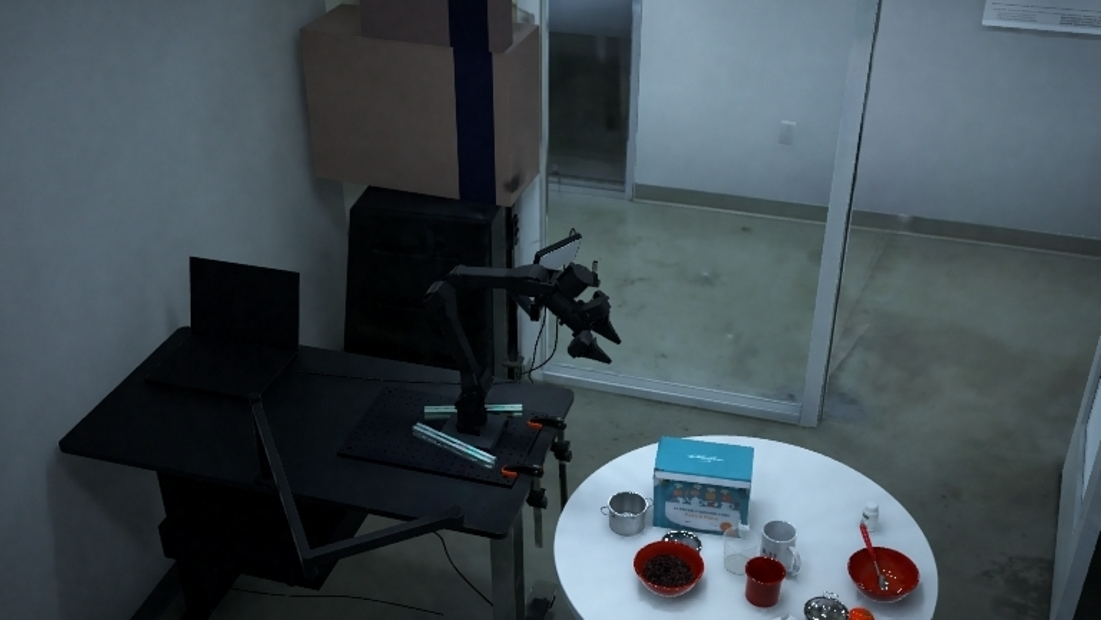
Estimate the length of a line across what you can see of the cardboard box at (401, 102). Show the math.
True size ≈ 78.9 cm
Opposite edges: (306, 92), (538, 117)
Apparent size = sqrt((538 - 306)^2 + (117 - 92)^2) = 233 px
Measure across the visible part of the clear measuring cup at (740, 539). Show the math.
True size ≈ 13.5 cm
Opposite edges: (740, 519), (740, 575)
Apparent size = 575 - 519 = 56 px
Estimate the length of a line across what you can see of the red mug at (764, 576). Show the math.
True size ≈ 11.5 cm
Opposite edges: (763, 608), (766, 557)
Apparent size = sqrt((766 - 763)^2 + (608 - 557)^2) = 51 px
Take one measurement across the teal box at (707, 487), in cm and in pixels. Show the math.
True size ≈ 23.2 cm
Opposite edges: (653, 481), (751, 493)
Apparent size = sqrt((751 - 653)^2 + (493 - 481)^2) = 99 px
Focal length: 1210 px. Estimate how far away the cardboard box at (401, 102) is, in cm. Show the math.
Depth = focal length * true size / apparent size = 1210 * 78.9 / 233 = 409.7 cm
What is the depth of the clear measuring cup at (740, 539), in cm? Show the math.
Depth = focal length * true size / apparent size = 1210 * 13.5 / 56 = 291.7 cm
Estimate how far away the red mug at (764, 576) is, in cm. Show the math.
Depth = focal length * true size / apparent size = 1210 * 11.5 / 51 = 272.8 cm
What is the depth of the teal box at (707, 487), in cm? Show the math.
Depth = focal length * true size / apparent size = 1210 * 23.2 / 99 = 283.6 cm
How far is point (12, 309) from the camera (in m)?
2.875
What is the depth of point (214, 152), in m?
3.673
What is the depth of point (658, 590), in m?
2.740
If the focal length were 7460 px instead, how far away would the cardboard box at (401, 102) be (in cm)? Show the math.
Depth = focal length * true size / apparent size = 7460 * 78.9 / 233 = 2526.2 cm
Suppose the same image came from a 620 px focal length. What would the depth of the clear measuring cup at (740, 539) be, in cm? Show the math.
Depth = focal length * true size / apparent size = 620 * 13.5 / 56 = 149.5 cm
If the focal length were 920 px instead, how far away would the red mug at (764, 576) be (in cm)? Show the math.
Depth = focal length * true size / apparent size = 920 * 11.5 / 51 = 207.5 cm
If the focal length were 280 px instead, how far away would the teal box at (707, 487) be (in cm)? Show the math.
Depth = focal length * true size / apparent size = 280 * 23.2 / 99 = 65.6 cm
